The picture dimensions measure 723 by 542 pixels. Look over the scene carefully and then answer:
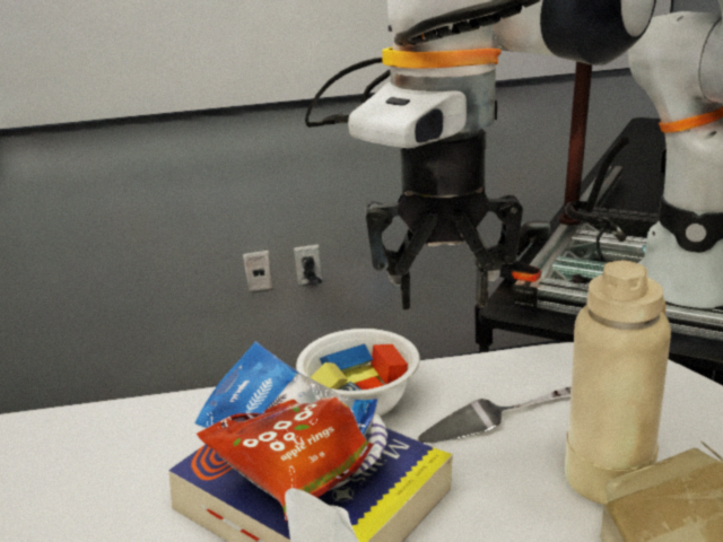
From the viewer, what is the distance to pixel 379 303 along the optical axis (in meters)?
2.255

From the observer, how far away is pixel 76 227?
202.8 cm

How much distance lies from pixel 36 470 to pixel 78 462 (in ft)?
0.156

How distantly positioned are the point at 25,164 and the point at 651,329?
169.7 cm

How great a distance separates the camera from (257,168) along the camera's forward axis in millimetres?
2032

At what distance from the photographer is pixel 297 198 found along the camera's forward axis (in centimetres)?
208.2

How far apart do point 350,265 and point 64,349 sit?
33.16 inches

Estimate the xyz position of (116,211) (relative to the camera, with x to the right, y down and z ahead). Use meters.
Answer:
(-0.646, -0.157, 2.026)

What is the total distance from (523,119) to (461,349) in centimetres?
73.4

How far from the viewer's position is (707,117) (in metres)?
1.006

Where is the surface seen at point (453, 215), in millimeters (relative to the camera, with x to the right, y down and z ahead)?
(82, -50, 674)

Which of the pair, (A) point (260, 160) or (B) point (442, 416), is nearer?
(B) point (442, 416)

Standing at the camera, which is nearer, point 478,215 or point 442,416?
point 478,215

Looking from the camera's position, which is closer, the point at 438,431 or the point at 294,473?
the point at 294,473

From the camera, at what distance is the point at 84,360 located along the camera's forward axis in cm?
219.4

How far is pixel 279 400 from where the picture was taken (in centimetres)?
81.2

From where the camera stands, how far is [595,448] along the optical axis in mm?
767

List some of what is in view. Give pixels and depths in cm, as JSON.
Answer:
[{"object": "tan water bottle lid", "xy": [623, 304], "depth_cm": 70.0}, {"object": "red snack bag", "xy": [313, 459], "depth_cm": 71.7}, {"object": "long blue block", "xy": [350, 357], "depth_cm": 99.1}]
